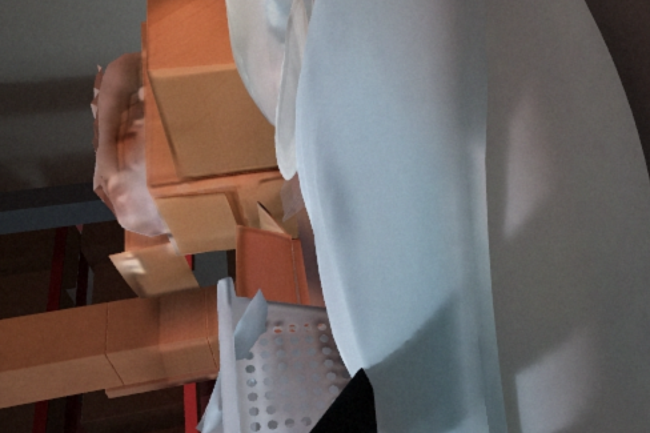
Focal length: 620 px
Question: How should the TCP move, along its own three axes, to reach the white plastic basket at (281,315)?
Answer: Go 0.120 m left, 0.231 m down and 0.345 m forward.

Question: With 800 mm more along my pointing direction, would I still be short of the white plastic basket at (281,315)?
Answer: No

